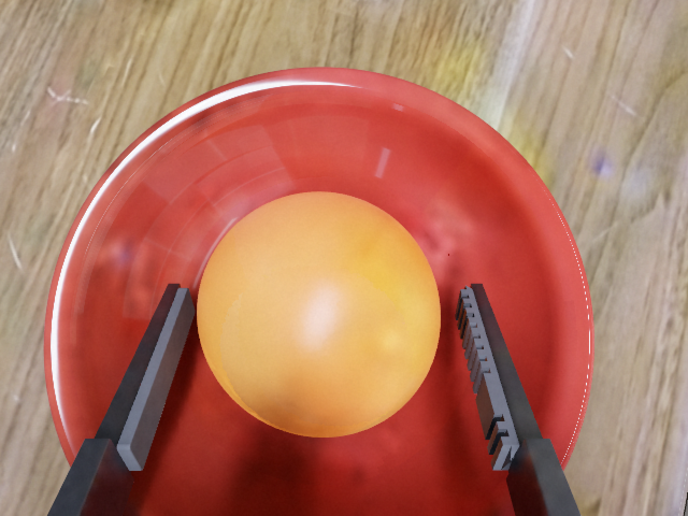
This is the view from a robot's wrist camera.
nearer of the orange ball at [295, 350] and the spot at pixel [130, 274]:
orange ball at [295, 350]
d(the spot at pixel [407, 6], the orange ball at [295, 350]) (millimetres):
180
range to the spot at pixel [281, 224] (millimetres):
128
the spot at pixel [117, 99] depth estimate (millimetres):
214
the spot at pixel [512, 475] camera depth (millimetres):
114
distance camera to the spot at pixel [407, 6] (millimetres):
223
